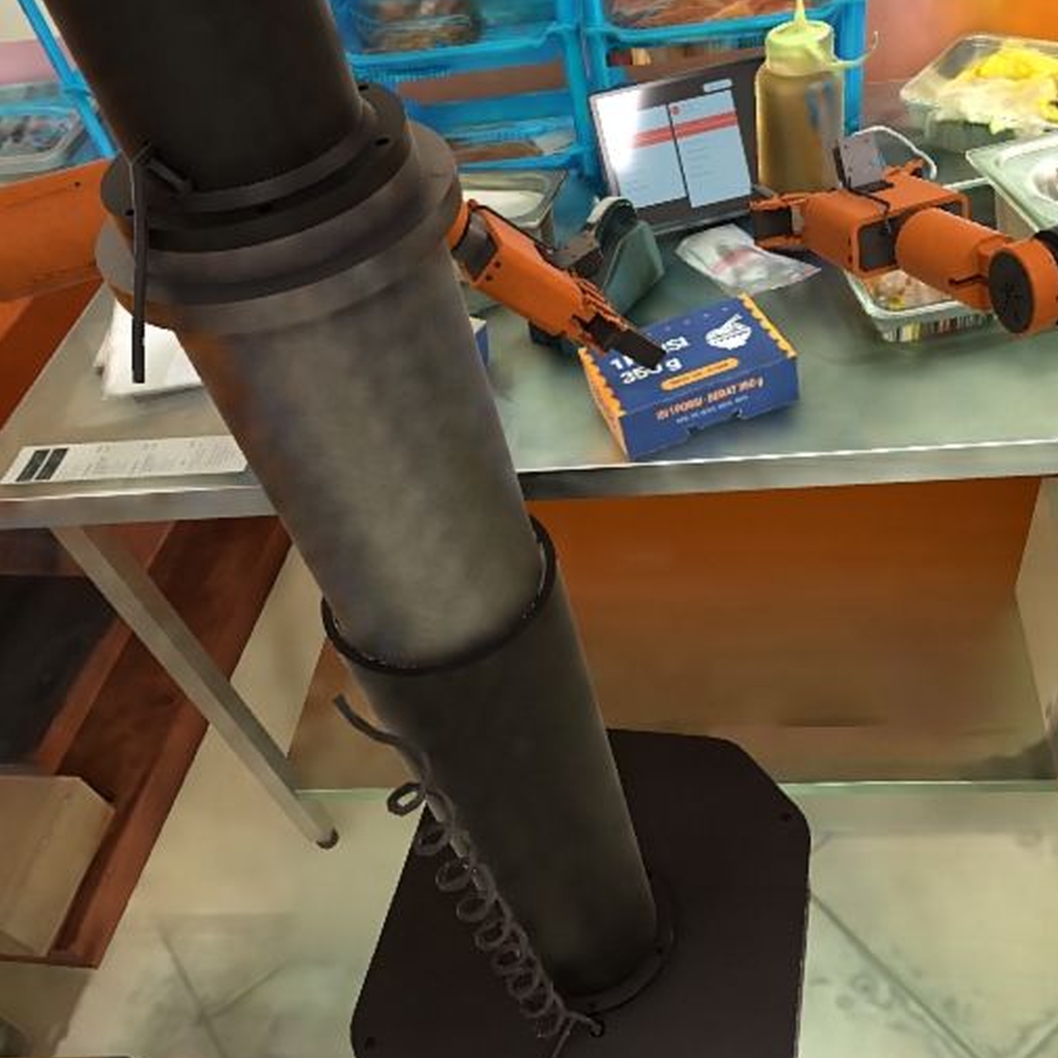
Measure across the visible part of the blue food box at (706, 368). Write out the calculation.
True size ≈ 17.8 cm
Edges: (599, 406), (785, 340)
Apparent size = sqrt((785 - 599)^2 + (406 - 340)^2) = 197 px
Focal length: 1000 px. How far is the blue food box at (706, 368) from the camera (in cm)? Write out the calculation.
Distance = focal length * true size / apparent size = 1000 * 17.8 / 197 = 90.4 cm
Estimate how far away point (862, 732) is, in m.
1.46
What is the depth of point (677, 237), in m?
1.13
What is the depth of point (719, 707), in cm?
151.7
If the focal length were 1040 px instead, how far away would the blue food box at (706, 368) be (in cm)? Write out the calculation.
Distance = focal length * true size / apparent size = 1040 * 17.8 / 197 = 94.0 cm
